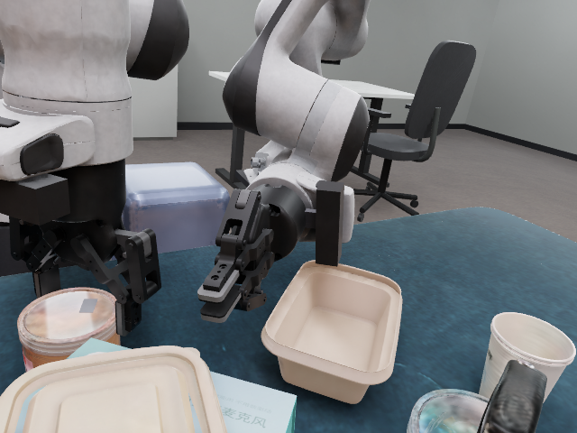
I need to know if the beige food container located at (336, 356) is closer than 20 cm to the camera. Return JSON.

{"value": false}

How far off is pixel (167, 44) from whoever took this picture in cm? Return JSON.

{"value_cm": 39.4}

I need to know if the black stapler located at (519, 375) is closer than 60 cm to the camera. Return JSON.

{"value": true}

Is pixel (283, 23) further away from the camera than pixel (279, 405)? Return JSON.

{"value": true}

